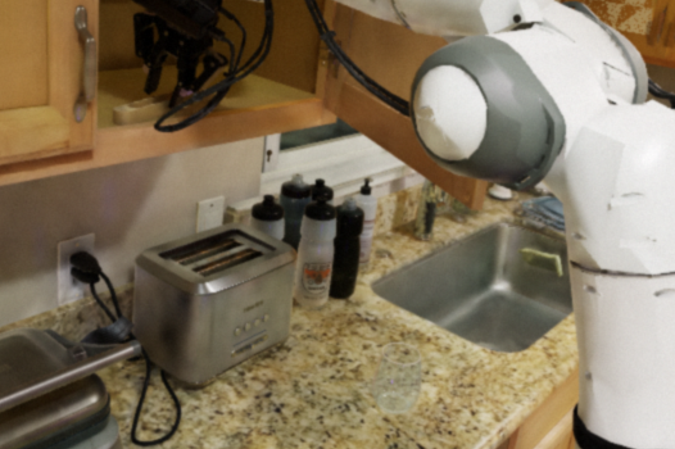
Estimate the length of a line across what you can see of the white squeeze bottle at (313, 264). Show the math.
Physical size ≈ 23.9 cm
Endpoints: (309, 306), (322, 196)
Size in pixels = √((322 − 309)² + (306 − 196)²) = 111 px
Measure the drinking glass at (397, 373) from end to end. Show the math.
Physical size ≈ 11.7 cm
Endpoints: (397, 342), (397, 414)
Size in pixels = 414 − 342 = 72 px
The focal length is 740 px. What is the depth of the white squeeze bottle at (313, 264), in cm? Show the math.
Depth = focal length × physical size ÷ size in pixels = 740 × 23.9 ÷ 111 = 159.3 cm
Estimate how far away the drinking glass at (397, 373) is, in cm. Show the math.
Depth = focal length × physical size ÷ size in pixels = 740 × 11.7 ÷ 72 = 120.2 cm
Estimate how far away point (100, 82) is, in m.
1.12
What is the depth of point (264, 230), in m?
1.47
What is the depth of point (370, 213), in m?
1.73
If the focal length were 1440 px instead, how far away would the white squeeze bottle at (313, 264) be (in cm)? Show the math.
Depth = focal length × physical size ÷ size in pixels = 1440 × 23.9 ÷ 111 = 310.1 cm
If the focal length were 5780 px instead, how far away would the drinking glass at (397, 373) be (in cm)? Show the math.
Depth = focal length × physical size ÷ size in pixels = 5780 × 11.7 ÷ 72 = 939.2 cm
